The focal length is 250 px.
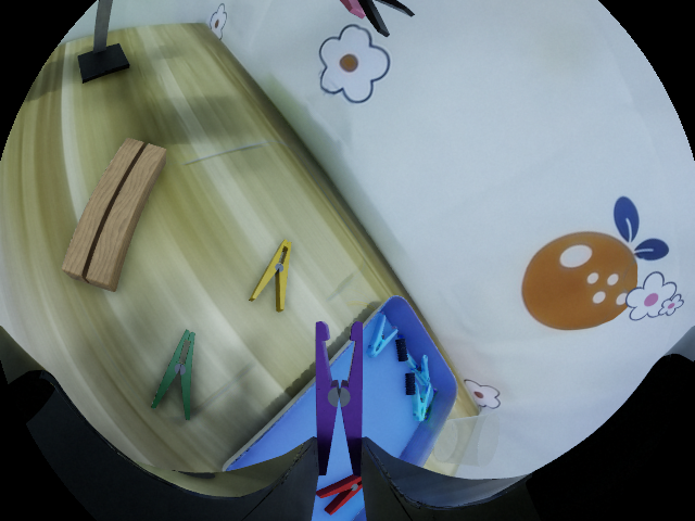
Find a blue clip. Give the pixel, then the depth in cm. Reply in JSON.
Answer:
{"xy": [420, 377], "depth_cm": 29.4}

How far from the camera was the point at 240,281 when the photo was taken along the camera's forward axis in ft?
0.703

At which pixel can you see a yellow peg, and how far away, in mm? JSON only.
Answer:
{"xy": [279, 276], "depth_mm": 228}

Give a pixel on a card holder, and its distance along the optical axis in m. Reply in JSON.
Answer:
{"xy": [104, 226], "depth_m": 0.128}

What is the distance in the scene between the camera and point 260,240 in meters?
0.241

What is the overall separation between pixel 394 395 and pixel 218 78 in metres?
0.510

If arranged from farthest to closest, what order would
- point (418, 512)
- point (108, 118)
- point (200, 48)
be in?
1. point (200, 48)
2. point (108, 118)
3. point (418, 512)

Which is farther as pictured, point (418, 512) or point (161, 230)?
point (161, 230)

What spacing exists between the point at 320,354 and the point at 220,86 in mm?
386

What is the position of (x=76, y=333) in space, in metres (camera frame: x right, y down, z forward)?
(-0.212, 0.057, 0.104)

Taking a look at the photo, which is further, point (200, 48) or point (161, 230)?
point (200, 48)

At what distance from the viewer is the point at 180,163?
8.19 inches

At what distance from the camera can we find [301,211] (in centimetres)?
28.6

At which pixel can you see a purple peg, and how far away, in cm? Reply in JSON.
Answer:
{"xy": [324, 417], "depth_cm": 8.6}

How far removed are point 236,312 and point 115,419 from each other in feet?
0.489

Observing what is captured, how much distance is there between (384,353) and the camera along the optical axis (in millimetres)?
284

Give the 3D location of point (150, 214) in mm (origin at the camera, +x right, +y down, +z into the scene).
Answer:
(-181, -42, 176)

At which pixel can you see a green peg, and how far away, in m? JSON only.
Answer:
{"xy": [171, 368], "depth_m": 0.141}

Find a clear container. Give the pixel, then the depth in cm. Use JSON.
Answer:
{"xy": [468, 445], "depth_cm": 23.8}

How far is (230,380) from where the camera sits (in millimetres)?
177

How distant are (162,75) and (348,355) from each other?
1.477 feet

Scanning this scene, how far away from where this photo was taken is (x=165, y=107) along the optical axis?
8.19 inches

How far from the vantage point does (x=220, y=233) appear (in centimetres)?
21.7
